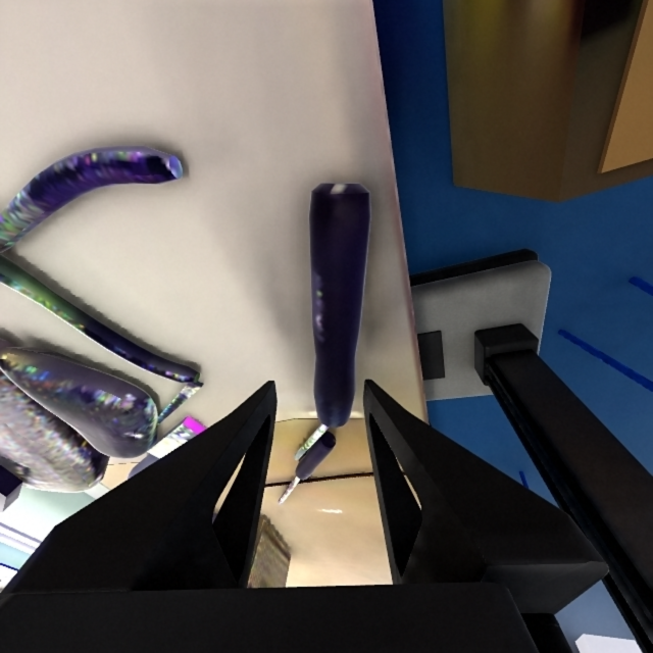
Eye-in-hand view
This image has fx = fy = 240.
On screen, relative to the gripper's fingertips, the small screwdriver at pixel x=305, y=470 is lower.
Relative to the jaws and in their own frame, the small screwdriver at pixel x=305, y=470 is 12 mm left, 102 mm down and 24 mm forward.
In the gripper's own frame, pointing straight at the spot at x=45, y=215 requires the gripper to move up.
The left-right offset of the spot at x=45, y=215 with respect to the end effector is 118 mm left.
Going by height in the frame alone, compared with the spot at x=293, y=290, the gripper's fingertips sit lower.
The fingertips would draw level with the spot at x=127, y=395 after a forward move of 38 mm.
